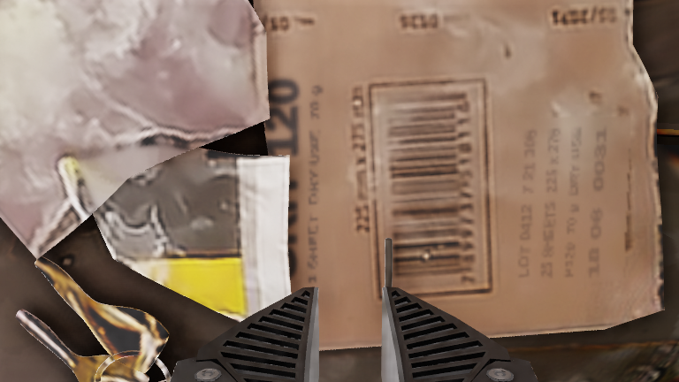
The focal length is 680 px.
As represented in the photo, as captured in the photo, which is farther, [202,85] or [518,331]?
[518,331]

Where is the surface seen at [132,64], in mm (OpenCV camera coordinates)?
(-67, -41, 221)

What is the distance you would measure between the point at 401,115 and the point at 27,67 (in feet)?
0.404

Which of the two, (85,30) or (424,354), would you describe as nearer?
(424,354)

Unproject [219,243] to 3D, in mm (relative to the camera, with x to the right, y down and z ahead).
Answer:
(-41, 18, 235)

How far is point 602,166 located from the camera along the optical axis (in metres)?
0.238

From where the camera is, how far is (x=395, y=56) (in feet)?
0.752

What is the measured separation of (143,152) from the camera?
226 mm

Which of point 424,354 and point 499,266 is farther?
point 499,266

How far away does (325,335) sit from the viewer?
24.1 centimetres

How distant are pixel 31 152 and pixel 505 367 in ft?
0.550

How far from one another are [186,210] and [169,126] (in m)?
0.029

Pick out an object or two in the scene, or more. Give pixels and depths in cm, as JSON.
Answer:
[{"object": "torn wrapper", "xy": [184, 219], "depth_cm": 23.3}]

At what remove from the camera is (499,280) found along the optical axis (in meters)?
0.241

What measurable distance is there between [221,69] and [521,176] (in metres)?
0.108

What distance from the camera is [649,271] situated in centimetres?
24.1

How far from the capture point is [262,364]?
149mm

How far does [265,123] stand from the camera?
0.229 metres
